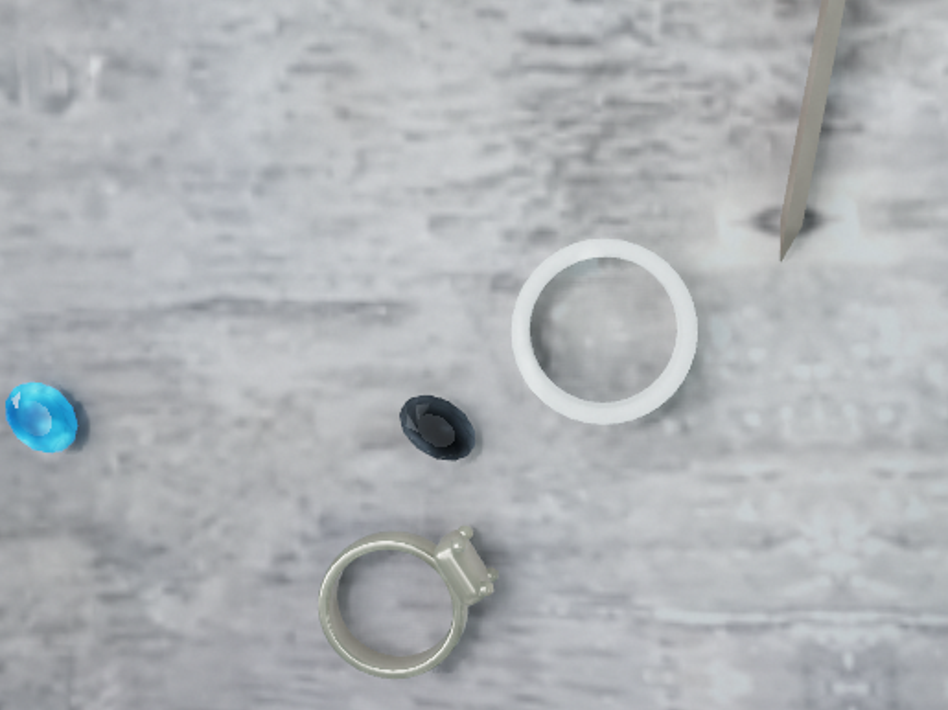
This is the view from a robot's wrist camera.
I need the width of the ring at (x=450, y=565). (in centimetres) 2.0
Would you say the white ring at (x=641, y=405) is wider than 3.6 centimetres? Write 1 for yes and 0 for no. 0
